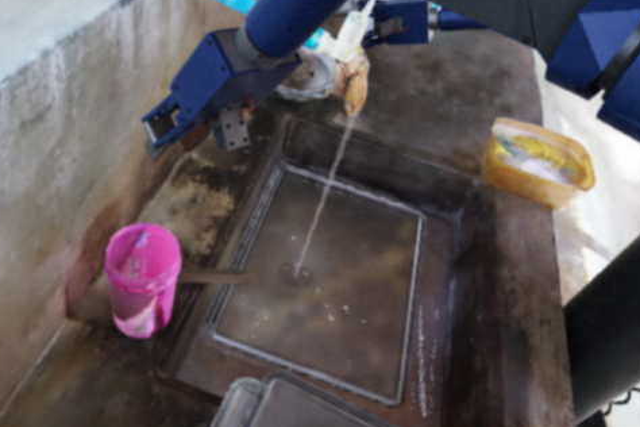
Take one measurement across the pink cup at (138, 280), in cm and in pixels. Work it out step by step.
Actual size ≈ 7.8 cm
Edge pixels: (109, 280), (176, 280)
Size in the image = 176 − 109 = 67 px
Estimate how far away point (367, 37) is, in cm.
106.2
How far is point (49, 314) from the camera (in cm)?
64.5
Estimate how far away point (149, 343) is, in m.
0.699
